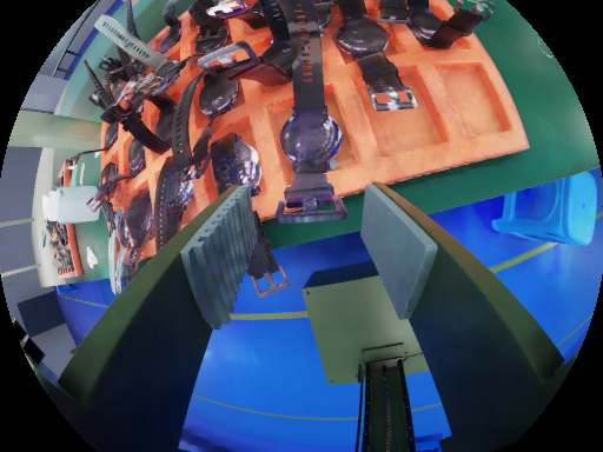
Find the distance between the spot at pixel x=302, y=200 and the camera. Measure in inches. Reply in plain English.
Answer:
It's about 3.6 inches away.
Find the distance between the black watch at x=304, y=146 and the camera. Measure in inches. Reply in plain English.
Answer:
It's about 5.5 inches away.
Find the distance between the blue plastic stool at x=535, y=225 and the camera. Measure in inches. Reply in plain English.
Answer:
It's about 17.1 inches away.
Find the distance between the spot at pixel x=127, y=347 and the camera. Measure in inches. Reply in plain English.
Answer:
It's about 0.7 inches away.
